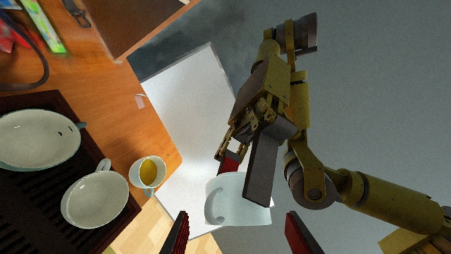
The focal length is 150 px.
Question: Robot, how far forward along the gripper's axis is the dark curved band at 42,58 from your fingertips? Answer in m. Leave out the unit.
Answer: 0.105

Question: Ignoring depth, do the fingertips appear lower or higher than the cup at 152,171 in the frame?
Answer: lower

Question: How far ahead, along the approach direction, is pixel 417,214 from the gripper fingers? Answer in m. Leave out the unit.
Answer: 0.114

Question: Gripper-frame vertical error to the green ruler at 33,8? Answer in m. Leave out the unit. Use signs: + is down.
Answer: -0.238

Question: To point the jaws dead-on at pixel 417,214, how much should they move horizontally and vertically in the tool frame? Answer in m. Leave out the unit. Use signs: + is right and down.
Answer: 0.342, 0.109

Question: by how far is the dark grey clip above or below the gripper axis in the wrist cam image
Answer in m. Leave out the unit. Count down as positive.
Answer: -0.264

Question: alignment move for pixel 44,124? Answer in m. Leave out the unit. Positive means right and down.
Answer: -0.229, -0.071

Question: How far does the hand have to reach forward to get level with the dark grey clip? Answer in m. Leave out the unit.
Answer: 0.198

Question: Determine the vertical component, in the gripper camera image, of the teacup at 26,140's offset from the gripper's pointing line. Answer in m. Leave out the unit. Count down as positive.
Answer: -0.054

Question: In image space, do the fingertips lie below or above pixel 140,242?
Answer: above

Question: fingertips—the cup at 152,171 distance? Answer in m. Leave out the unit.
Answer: 0.251

